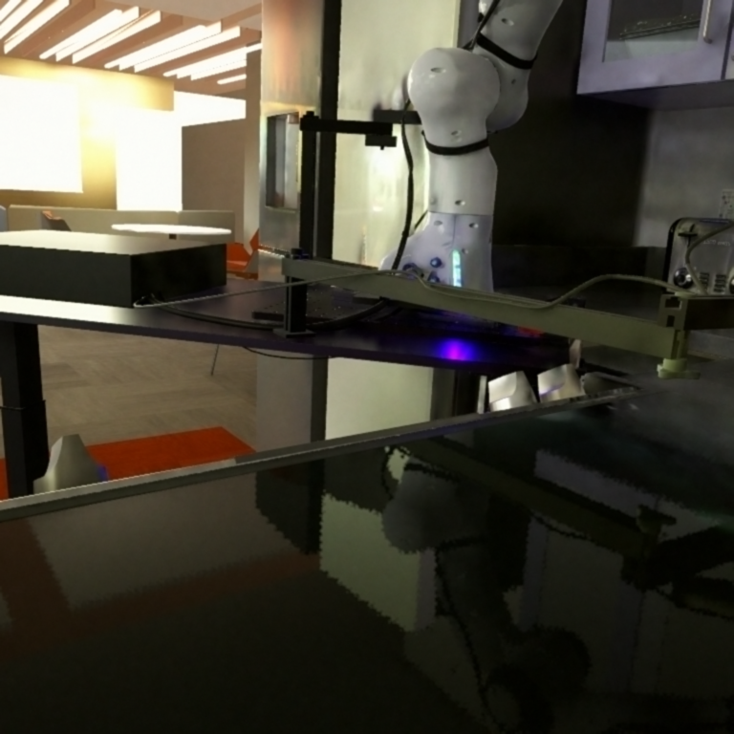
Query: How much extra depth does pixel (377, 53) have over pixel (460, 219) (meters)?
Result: 0.56 m
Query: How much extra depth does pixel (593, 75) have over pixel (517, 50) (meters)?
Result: 0.61 m
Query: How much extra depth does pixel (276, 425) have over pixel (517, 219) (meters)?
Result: 0.58 m
